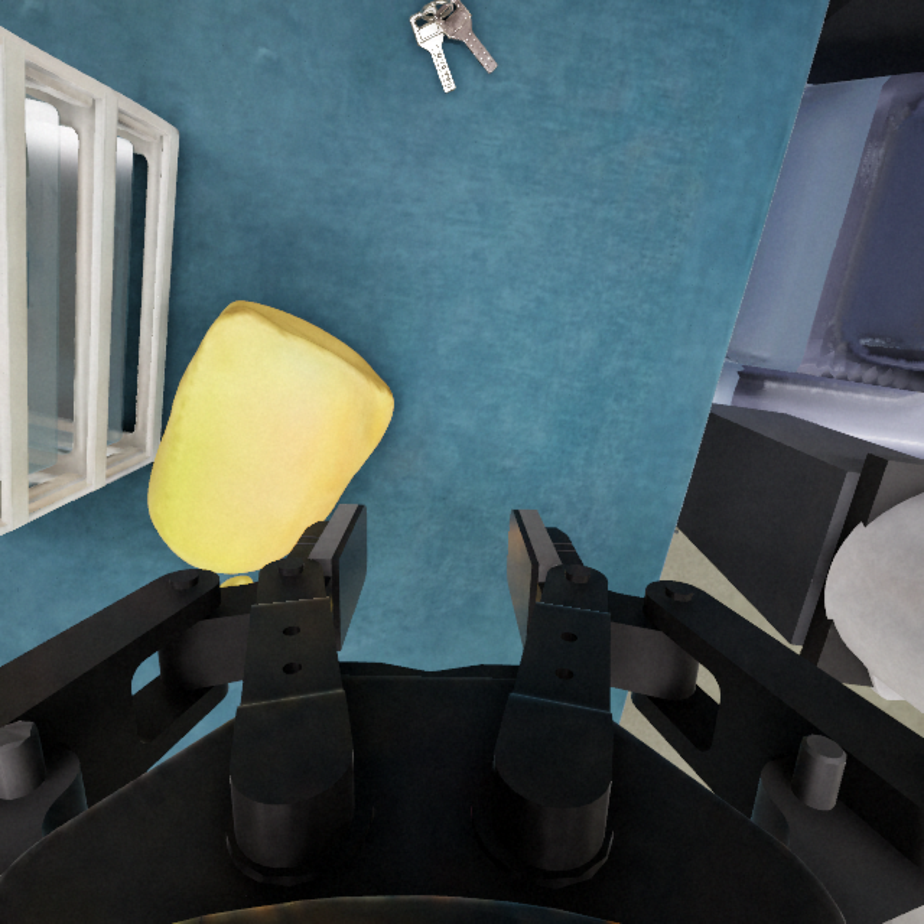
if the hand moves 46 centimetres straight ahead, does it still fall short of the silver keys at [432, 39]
nope
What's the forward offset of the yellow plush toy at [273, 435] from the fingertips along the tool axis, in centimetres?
It's 15.8 centimetres.
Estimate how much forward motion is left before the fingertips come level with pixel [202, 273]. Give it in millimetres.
250 millimetres ahead.
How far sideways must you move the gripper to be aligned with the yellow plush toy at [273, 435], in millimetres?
It's 91 millimetres left.
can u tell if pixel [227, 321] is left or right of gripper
For pixel [227, 321], it's left.
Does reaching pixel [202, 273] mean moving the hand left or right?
Easy: left.
